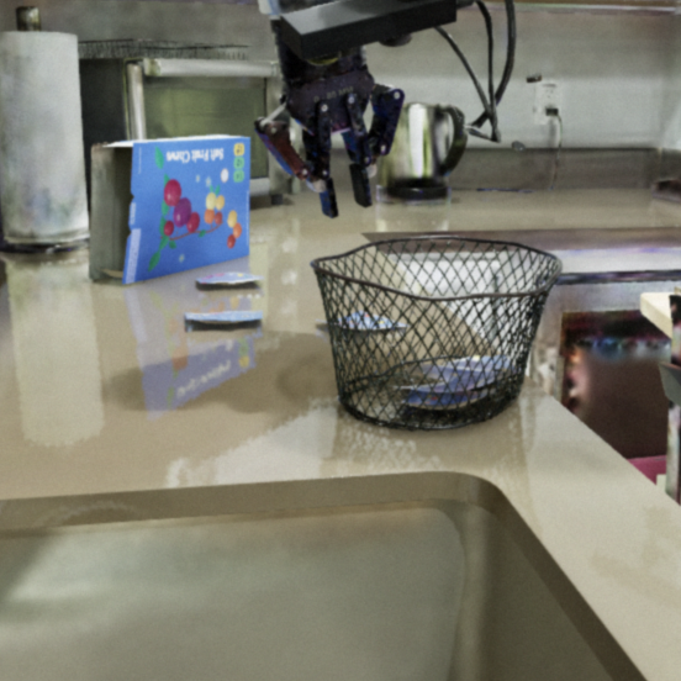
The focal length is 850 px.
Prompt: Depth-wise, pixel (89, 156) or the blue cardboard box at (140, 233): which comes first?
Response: blue cardboard box at (140, 233)

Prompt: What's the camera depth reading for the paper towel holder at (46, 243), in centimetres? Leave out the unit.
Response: 123.2

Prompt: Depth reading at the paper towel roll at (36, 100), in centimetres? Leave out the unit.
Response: 119.1

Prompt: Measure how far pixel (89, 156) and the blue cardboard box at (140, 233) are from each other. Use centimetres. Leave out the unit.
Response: 55.7

